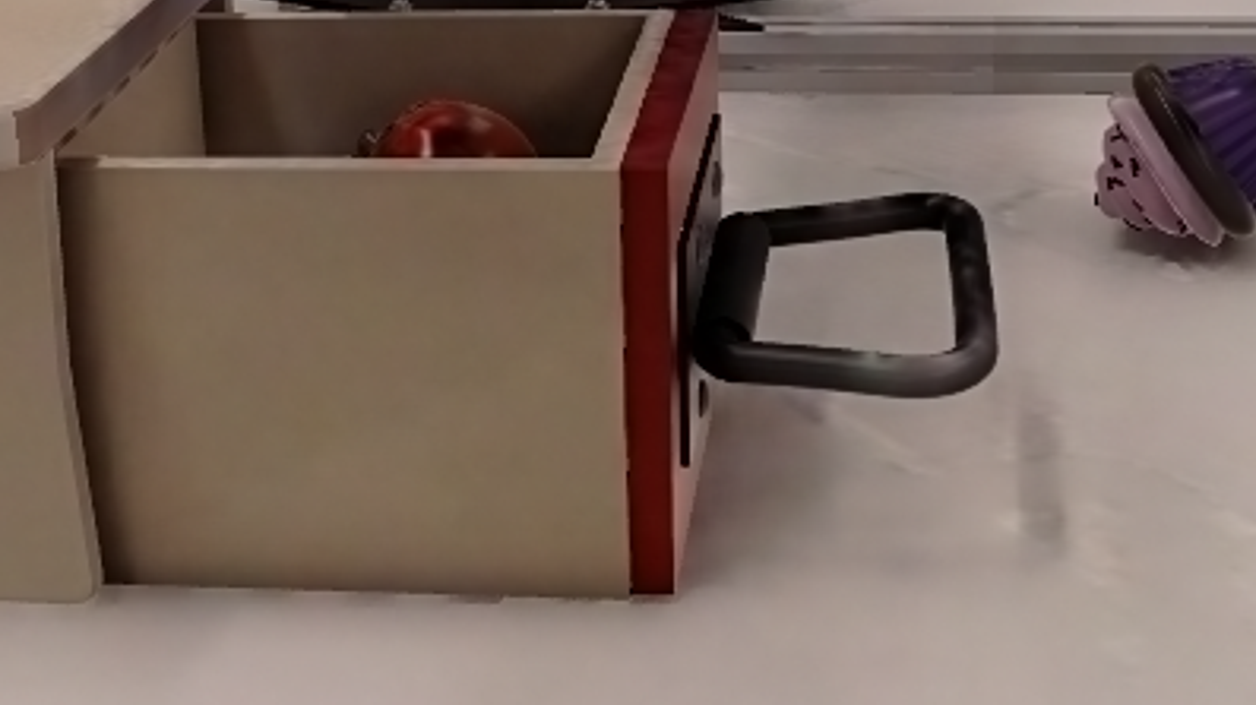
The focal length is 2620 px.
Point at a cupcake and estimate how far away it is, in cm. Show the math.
Location: (1213, 172)
Opposite edges: (1188, 233), (1217, 60)
Apparent span = √((1217 - 1188)² + (233 - 60)²) = 175 px
Real span ≈ 4.6 cm
Depth = focal length × real span / apparent span = 2620 × 4.6 / 175 = 68.9 cm
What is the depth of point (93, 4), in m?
0.532
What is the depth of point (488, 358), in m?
0.493
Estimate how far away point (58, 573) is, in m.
0.510
